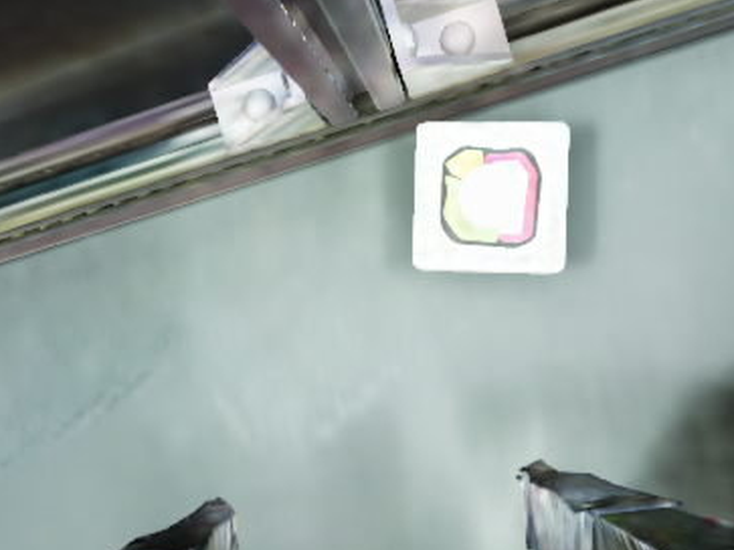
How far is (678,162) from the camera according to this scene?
0.222 metres

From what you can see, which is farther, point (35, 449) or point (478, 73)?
point (35, 449)

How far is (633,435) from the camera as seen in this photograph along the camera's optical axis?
0.222 metres

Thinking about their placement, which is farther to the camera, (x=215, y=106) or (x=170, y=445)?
(x=170, y=445)

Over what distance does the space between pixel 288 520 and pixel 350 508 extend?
0.019 m

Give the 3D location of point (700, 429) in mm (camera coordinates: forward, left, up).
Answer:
(220, -88, -41)

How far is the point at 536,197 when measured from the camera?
205 millimetres

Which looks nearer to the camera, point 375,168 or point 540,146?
point 540,146

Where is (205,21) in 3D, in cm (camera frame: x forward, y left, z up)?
(21.5, 4.2, 6.5)

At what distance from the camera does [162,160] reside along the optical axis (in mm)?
221

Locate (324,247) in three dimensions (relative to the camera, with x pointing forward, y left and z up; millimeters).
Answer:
(234, 12, 8)

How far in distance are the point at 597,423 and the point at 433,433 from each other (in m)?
0.044

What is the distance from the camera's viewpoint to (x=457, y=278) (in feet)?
0.751

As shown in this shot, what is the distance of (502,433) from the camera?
0.743ft

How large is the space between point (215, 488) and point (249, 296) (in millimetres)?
56

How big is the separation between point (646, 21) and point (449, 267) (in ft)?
0.250

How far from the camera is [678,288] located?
0.221m

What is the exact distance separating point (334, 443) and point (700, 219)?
0.379 feet

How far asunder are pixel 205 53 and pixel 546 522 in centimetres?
16.4

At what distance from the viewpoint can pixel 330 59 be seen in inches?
7.14

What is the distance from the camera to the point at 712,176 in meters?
0.221
